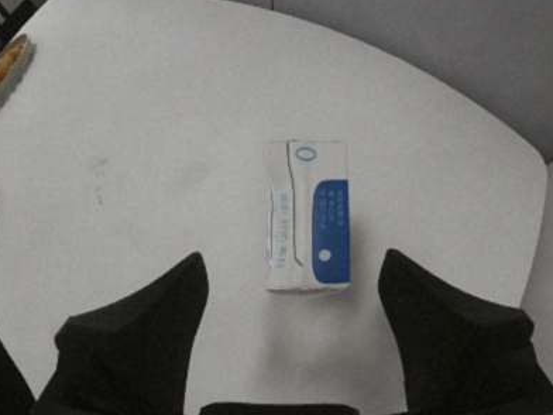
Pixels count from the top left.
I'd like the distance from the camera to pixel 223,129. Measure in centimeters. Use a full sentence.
The estimated depth of pixel 223,129 from the camera is 24.4 cm.

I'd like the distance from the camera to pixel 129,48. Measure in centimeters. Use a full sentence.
The estimated depth of pixel 129,48 from the camera is 29.5 cm.

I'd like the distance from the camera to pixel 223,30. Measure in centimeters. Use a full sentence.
The estimated depth of pixel 223,30 from the camera is 28.3 cm.

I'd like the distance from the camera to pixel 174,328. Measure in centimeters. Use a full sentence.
The estimated depth of pixel 174,328 from the camera is 8.4 cm.

